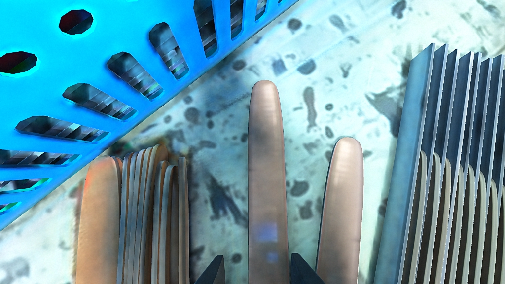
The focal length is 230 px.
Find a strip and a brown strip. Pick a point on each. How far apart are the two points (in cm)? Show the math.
Strip: pixel (181, 166), depth ~ 11.6 cm
Brown strip: pixel (270, 133), depth ~ 13.3 cm
Offset in the image plane ~ 5.0 cm
Depth offset = 13.3 - 11.6 = 1.7 cm
Distance = sqrt(offset in the image plane**2 + depth offset**2) = sqrt(5.0**2 + 1.7**2) = 5.3 cm
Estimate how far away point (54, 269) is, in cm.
12.3
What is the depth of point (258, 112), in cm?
13.6
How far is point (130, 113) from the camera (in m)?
0.135
